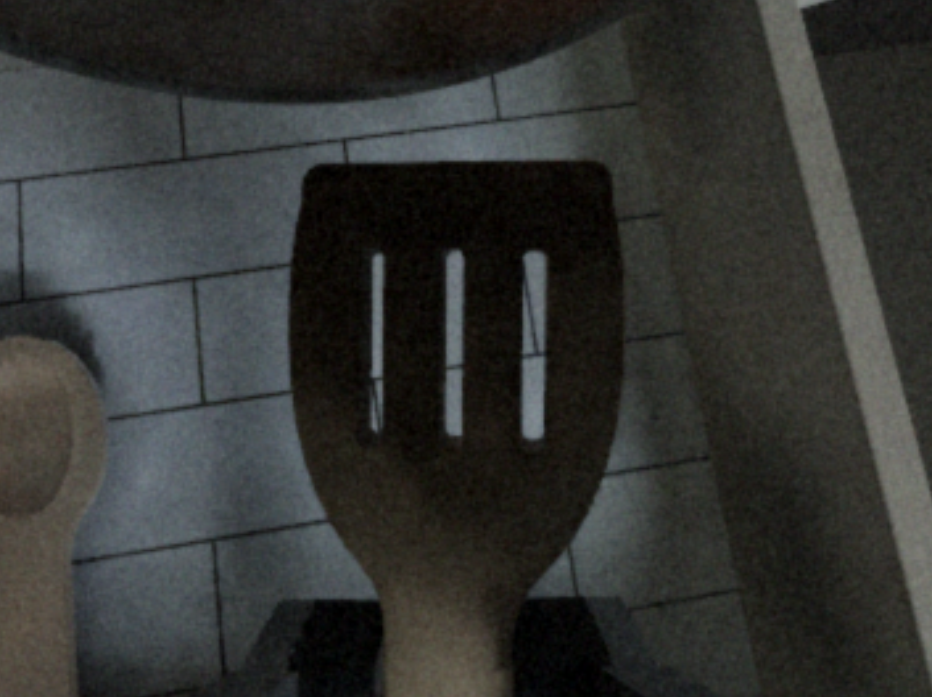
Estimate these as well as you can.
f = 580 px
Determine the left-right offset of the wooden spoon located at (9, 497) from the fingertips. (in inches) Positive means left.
4
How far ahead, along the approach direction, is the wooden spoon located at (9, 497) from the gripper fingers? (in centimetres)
6
